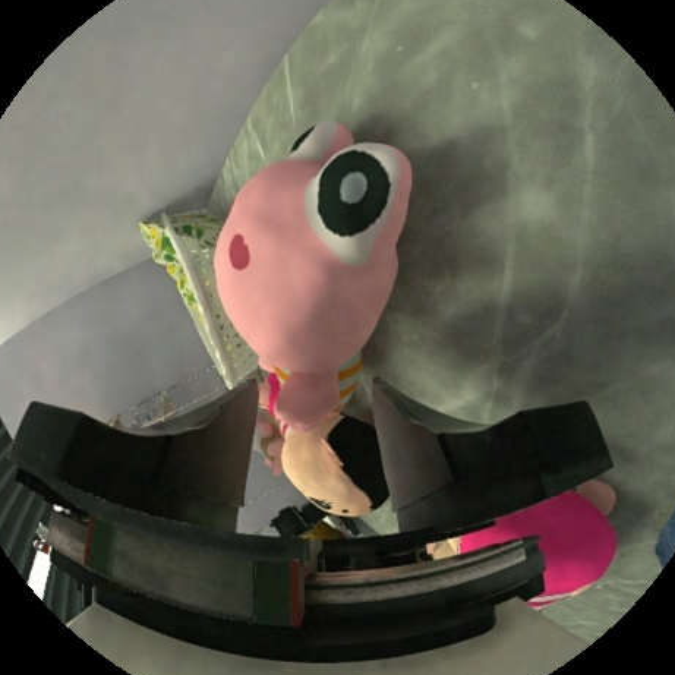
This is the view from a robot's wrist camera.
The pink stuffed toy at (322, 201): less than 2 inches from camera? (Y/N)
N
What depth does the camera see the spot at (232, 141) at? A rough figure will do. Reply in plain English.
The spot at (232, 141) appears at a camera distance of 9 inches.
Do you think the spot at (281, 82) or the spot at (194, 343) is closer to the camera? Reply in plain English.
When the spot at (281, 82) and the spot at (194, 343) are compared by distance to the camera, the closer is the spot at (281, 82).
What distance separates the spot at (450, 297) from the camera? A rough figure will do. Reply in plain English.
The spot at (450, 297) appears at a camera distance of 5 inches.
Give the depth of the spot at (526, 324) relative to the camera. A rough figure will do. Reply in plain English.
From where the picture was taken, the spot at (526, 324) is about 4 inches away.
